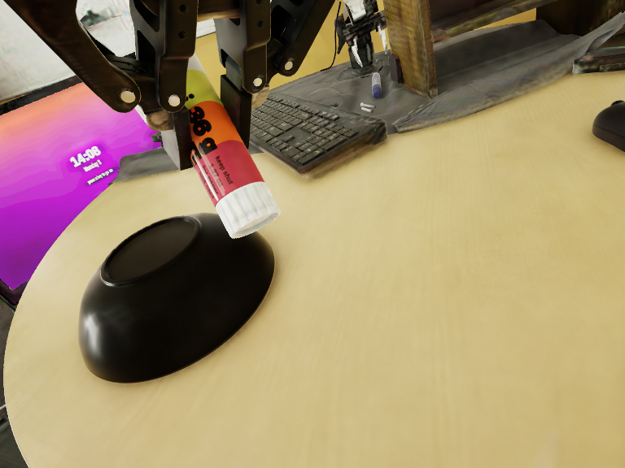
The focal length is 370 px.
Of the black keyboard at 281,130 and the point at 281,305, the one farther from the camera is the black keyboard at 281,130.
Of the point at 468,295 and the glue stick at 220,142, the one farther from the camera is the point at 468,295.
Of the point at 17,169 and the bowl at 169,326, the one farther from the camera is the point at 17,169.
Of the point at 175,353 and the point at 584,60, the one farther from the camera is the point at 584,60.
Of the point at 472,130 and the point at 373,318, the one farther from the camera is the point at 472,130.
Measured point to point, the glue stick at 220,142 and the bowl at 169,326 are 16.7 centimeters apart.
